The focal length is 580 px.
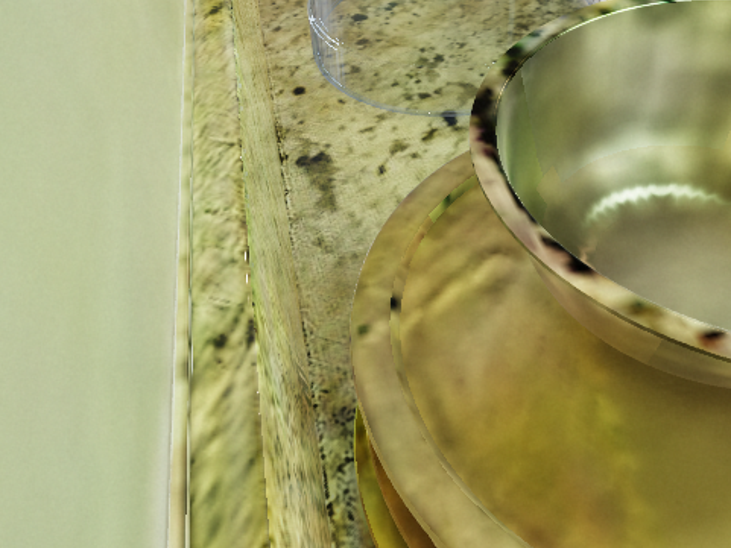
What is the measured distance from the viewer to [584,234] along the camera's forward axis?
19.4 cm

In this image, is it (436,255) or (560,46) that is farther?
(436,255)

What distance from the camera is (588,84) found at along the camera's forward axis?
18.8cm

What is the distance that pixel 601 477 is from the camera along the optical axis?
0.147 m

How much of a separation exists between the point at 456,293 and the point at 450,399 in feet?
0.124

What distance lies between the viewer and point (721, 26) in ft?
0.594

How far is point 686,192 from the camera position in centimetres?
20.0

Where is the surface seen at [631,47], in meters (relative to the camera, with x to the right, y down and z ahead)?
(0.085, -0.072, 0.186)

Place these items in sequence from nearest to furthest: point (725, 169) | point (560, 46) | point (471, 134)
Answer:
point (471, 134), point (560, 46), point (725, 169)

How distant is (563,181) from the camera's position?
0.195m

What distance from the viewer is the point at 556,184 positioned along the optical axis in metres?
0.194

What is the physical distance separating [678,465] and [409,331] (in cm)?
8.0

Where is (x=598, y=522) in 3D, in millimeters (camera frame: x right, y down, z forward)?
(57, 61, 141)

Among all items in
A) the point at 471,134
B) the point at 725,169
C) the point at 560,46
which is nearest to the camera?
the point at 471,134

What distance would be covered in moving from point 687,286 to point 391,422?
4.00 inches

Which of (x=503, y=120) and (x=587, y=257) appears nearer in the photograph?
(x=503, y=120)

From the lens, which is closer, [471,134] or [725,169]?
[471,134]

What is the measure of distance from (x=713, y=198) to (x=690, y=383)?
0.240 feet

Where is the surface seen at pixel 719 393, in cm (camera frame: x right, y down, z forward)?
(9.7, 3.3, 15.8)

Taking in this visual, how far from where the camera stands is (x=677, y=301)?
0.175 meters

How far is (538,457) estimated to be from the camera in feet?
0.499

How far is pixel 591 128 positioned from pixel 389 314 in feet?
0.311

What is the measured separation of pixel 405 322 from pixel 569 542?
0.076 metres
